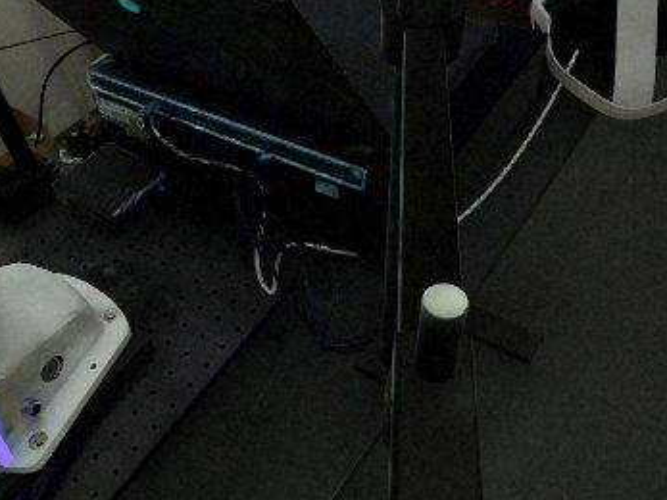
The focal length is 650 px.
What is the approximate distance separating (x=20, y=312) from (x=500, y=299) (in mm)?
1290

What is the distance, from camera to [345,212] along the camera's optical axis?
0.685m

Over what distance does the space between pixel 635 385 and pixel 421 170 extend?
4.499ft

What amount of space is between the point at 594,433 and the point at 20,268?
3.955ft

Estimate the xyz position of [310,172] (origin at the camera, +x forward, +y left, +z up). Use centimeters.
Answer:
(68.1, 2.5, 8.1)

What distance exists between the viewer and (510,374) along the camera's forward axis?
148.9 cm

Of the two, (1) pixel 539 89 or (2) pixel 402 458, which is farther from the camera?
(1) pixel 539 89

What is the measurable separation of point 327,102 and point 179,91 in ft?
0.749

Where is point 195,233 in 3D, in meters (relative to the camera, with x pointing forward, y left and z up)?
(0.744, 0.161, 0.019)

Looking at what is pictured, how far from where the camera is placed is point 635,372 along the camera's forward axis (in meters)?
1.492

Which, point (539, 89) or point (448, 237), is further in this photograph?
point (539, 89)

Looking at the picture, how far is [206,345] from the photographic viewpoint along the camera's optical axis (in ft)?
2.108

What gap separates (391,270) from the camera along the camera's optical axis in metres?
0.518

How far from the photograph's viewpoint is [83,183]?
0.767 m

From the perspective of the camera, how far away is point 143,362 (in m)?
0.605

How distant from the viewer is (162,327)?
2.156 feet

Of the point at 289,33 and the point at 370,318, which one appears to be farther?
the point at 370,318
